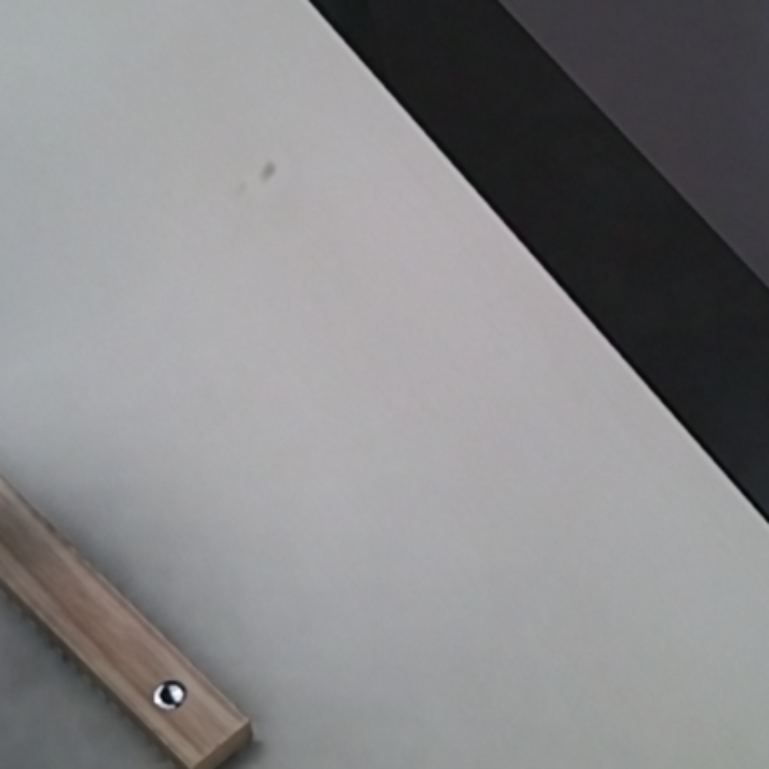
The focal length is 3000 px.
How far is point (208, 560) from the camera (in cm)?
72.3
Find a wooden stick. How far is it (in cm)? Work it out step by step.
Location: (176, 699)
Edges: (49, 637), (107, 579)
Apparent span = √((107 − 49)² + (637 − 579)²) = 82 px
Real span ≈ 1.9 cm
Distance from the camera = focal length × real span / apparent span = 3000 × 1.9 / 82 = 69.5 cm
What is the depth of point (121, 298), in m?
0.78
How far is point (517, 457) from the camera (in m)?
0.73
